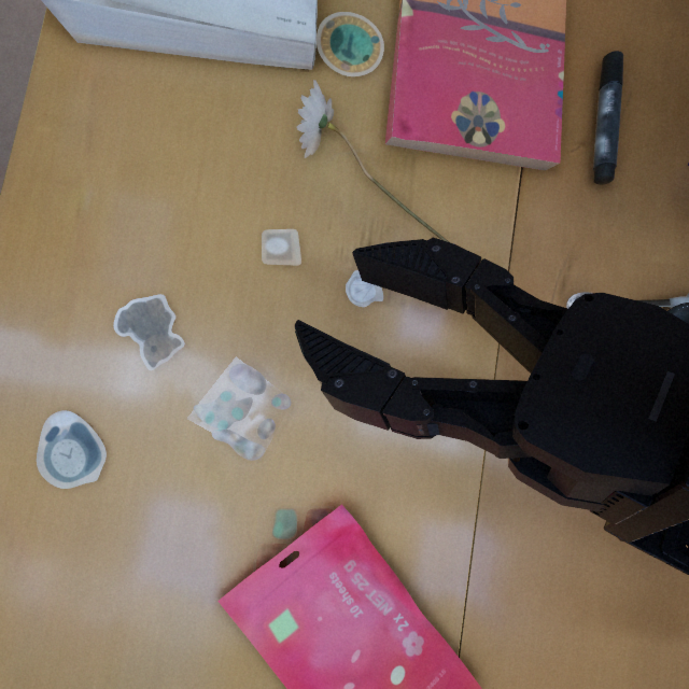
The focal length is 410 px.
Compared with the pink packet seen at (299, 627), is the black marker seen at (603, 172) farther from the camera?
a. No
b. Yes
b.
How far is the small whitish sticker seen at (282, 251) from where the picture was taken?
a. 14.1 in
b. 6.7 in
a.
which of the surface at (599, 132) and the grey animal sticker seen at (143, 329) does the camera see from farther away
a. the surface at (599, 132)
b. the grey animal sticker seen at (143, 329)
a.
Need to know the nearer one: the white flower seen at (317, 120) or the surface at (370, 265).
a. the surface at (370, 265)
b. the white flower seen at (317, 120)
a.
